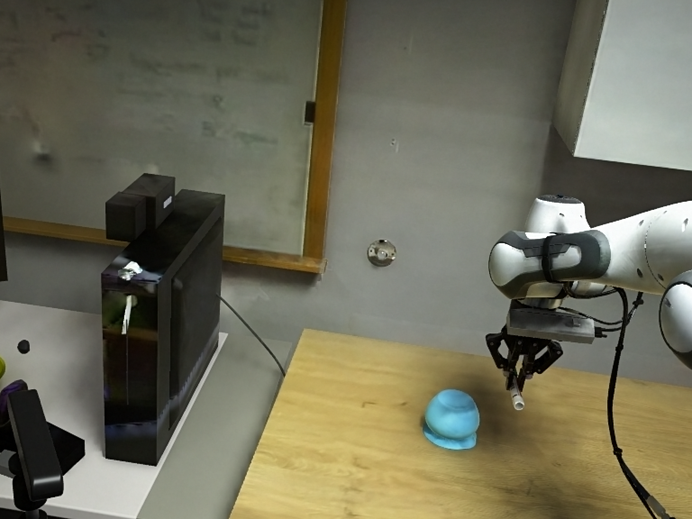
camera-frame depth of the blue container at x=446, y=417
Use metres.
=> 1.37 metres
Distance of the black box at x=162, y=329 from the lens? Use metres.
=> 1.42 metres
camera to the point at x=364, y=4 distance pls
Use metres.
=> 1.78 metres
